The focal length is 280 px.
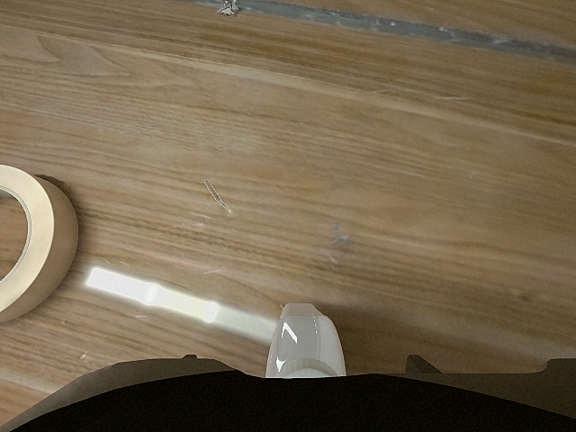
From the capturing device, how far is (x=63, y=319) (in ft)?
0.68

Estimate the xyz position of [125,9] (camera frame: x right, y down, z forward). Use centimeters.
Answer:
(-16.1, -20.5, 27.8)

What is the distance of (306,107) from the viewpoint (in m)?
0.25

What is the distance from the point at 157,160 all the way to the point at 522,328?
31.0 cm

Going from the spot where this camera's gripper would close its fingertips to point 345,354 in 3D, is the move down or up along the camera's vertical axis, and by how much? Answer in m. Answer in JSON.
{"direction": "down", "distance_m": 0.036}

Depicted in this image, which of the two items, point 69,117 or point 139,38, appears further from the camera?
point 139,38

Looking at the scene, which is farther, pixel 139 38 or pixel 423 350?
pixel 139 38

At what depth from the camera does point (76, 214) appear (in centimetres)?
22.6

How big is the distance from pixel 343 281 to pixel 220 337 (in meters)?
0.10

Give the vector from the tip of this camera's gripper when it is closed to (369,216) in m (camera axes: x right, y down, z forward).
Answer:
(0.059, -0.062, 0.107)

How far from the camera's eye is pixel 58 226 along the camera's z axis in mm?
203

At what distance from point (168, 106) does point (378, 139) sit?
0.614ft

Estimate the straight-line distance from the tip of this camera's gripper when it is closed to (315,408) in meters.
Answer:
0.11

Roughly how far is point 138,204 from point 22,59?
19.3 cm

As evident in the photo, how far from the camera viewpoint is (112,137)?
0.24 meters

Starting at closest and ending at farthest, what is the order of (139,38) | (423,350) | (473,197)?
(423,350), (473,197), (139,38)

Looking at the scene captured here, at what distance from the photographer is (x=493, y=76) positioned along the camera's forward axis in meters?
0.26

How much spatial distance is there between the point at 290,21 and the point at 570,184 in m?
0.28

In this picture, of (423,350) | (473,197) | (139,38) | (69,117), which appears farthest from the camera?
(139,38)

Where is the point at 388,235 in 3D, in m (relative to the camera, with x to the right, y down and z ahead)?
(0.079, 0.015, 0.220)

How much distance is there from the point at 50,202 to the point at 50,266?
47mm

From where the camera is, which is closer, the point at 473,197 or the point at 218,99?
the point at 473,197

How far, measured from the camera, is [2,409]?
0.19m

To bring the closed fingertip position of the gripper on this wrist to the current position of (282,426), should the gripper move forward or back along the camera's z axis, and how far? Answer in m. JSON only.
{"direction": "back", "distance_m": 0.101}

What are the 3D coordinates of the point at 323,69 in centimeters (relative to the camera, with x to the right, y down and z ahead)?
(3.3, -13.5, 25.8)

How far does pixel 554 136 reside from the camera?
23.9 centimetres

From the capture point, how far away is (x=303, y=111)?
24.8 cm
